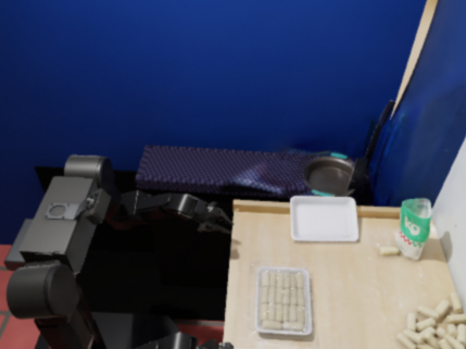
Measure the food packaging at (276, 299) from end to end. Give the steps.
Real size: about 20.3 cm
Edges: (250, 299), (314, 301)
Apparent size = sqrt((314 - 250)^2 + (301 - 299)^2) = 64 px
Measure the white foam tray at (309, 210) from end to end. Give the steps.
Real size: about 24.0 cm
Edges: (291, 218), (357, 218)
Apparent size = 357 - 291 = 66 px
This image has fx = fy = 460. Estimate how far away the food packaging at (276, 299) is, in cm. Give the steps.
Distance = focal length * real size / apparent size = 460 * 20.3 / 64 = 145.9 cm
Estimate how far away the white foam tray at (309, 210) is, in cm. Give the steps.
Distance = focal length * real size / apparent size = 460 * 24.0 / 66 = 167.3 cm
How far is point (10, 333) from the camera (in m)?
2.269
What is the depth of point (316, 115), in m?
1.915
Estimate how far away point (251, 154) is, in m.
2.039
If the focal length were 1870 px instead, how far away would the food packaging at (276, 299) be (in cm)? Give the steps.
Distance = focal length * real size / apparent size = 1870 * 20.3 / 64 = 593.1 cm
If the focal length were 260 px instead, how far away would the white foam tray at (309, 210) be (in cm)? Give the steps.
Distance = focal length * real size / apparent size = 260 * 24.0 / 66 = 94.5 cm
